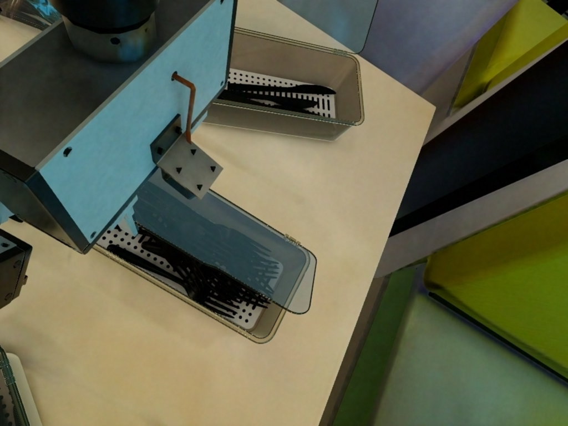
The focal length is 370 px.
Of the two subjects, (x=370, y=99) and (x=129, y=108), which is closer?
(x=129, y=108)

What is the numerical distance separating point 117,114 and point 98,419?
0.326 m

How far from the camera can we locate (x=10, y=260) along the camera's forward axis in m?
0.219

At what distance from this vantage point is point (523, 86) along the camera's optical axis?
2.222 ft

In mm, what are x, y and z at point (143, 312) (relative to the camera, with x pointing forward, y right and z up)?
(396, -148, -105)

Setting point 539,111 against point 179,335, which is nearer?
point 179,335

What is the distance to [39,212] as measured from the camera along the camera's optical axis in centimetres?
16.3

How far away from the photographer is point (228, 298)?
0.412 metres

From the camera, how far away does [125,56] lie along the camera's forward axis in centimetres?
15.8

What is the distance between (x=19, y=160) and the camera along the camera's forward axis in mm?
134

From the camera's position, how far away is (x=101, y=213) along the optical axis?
0.195m

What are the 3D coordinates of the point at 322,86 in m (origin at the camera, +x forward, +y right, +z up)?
(0.546, 0.056, 0.184)

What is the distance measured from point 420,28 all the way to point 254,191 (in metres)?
0.590

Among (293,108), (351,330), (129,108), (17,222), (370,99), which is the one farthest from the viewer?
(370,99)

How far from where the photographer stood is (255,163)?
0.489 meters

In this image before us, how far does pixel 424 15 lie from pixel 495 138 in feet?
1.010

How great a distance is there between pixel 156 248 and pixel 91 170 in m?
0.249
